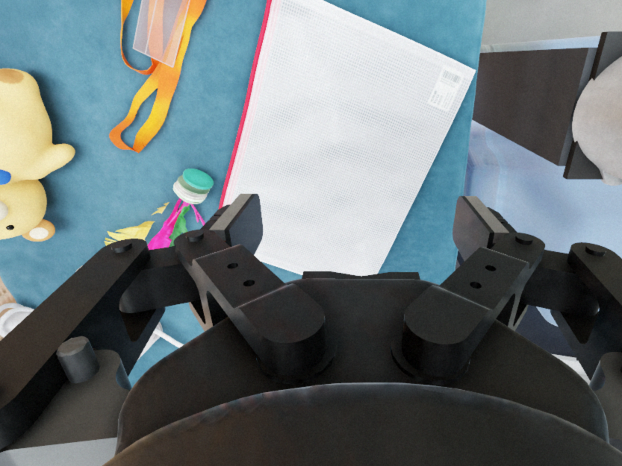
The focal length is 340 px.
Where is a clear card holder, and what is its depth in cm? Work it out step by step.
Position in the image: (152, 18)
Opposite edges: (140, 7), (186, 16)
Apparent size = √((186 - 140)² + (16 - 7)²) = 47 px
Physical size ≈ 4.9 cm
Depth = focal length × physical size / apparent size = 340 × 4.9 / 47 = 35.4 cm
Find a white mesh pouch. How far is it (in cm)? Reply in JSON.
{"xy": [322, 121], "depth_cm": 41.4}
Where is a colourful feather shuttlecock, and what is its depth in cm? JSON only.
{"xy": [194, 193], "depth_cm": 42.4}
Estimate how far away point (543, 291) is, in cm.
10.2
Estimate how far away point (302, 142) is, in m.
0.426
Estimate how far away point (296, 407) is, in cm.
2.7
